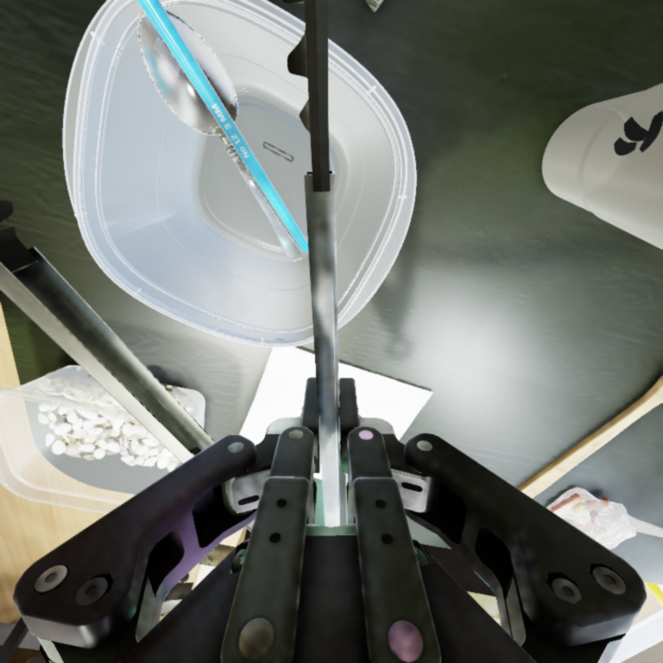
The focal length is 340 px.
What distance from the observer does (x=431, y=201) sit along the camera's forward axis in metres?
0.25

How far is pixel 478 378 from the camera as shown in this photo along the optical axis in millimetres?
336

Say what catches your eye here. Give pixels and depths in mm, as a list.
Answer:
- wooden spoon [630,412]: 345 mm
- blue rod [170,34]: 138 mm

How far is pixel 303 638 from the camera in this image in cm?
6.3

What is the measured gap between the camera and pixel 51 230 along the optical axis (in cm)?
26.7

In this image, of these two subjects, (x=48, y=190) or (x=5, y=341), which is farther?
(x=5, y=341)

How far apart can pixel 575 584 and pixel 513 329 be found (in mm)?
270

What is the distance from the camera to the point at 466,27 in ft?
0.67

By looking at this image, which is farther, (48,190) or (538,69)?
(48,190)

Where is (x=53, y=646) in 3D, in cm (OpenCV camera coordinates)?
(-5.6, 6.3, 6.8)

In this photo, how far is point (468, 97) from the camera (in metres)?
0.22

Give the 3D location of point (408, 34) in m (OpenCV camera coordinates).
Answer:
(0.047, -0.179, 0.206)

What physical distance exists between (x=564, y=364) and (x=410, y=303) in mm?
167

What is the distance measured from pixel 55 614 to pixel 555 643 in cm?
9.7

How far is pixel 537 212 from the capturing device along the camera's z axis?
0.26 meters

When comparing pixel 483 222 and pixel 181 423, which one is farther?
pixel 483 222

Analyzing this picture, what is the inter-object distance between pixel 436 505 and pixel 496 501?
0.03 meters

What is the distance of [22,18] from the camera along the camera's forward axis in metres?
0.20
